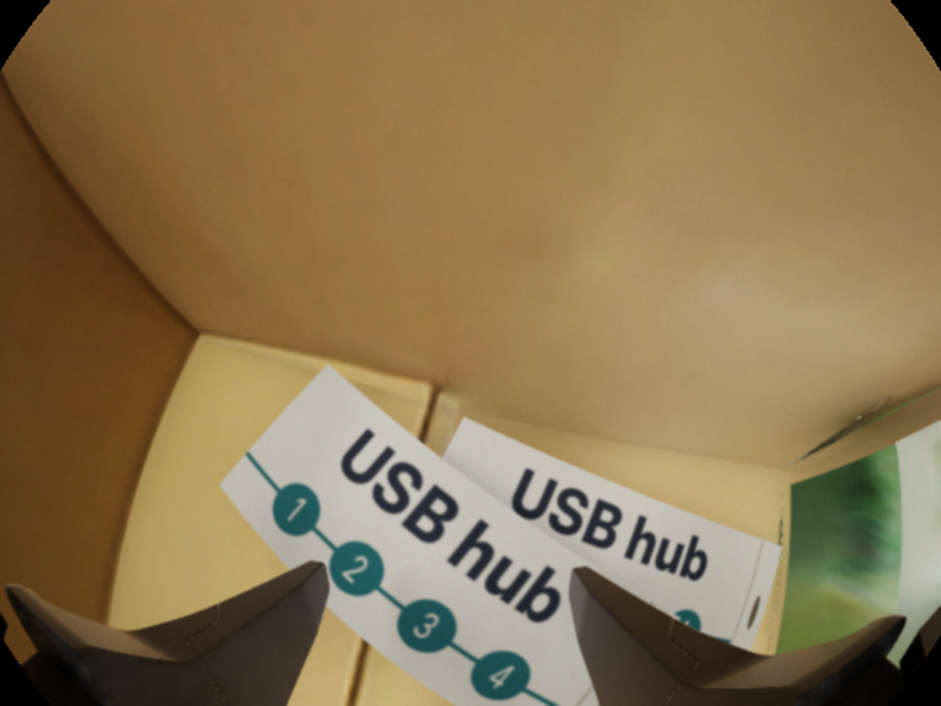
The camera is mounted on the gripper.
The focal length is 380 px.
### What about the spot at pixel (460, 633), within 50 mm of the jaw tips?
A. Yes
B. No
A

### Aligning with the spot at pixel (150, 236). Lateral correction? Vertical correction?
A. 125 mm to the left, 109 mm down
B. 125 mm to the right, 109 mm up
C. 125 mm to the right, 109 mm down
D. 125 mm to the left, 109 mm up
D

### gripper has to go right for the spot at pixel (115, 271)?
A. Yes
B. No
B

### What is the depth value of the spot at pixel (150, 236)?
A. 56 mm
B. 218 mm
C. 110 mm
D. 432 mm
C

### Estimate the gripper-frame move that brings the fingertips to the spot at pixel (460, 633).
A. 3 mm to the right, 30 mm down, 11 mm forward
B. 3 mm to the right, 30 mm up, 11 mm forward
A

